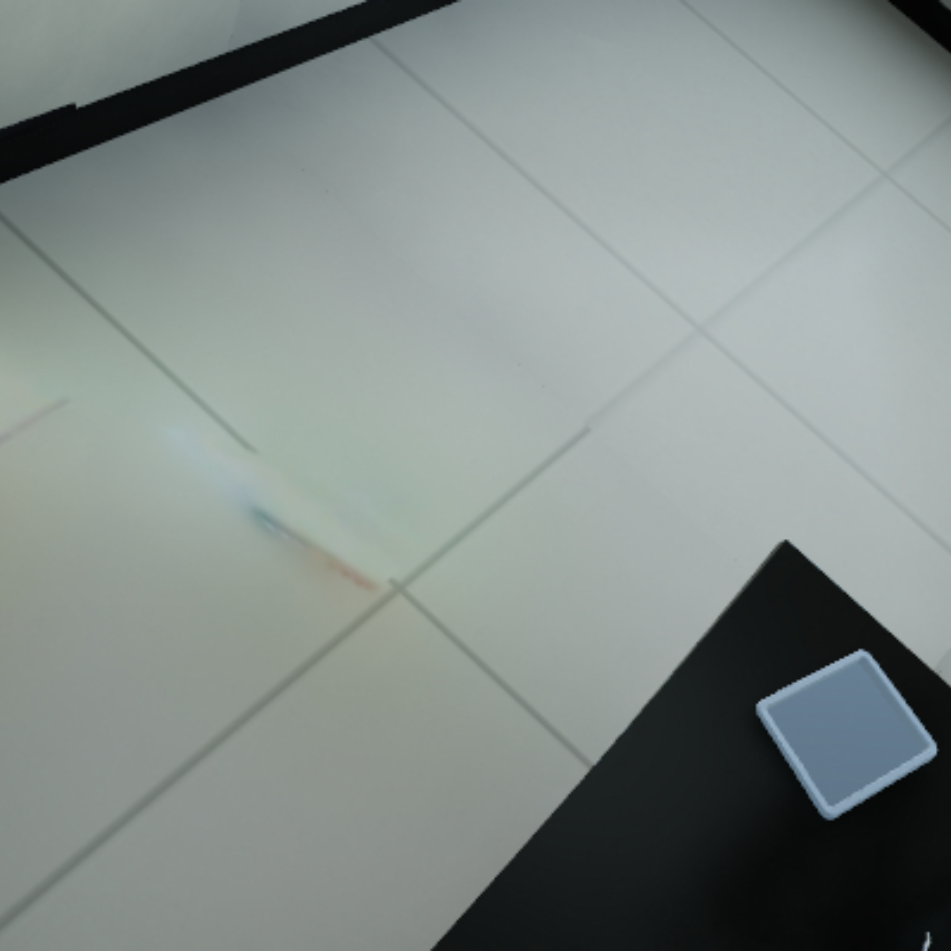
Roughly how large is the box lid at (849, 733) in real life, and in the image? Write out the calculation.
Actual span ≈ 12.8 cm
Endpoints: (812, 675), (884, 789)
Span in pixels = √((884 − 812)² + (789 − 675)²) = 135 px
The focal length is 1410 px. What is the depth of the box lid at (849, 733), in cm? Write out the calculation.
Distance = focal length × actual span ÷ span in pixels = 1410 × 12.8 ÷ 135 = 133.7 cm
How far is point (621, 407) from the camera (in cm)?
218.0
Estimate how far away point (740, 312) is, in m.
2.449
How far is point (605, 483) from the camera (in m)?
2.070
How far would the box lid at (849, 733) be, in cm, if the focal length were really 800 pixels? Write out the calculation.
Distance = focal length × actual span ÷ span in pixels = 800 × 12.8 ÷ 135 = 75.9 cm
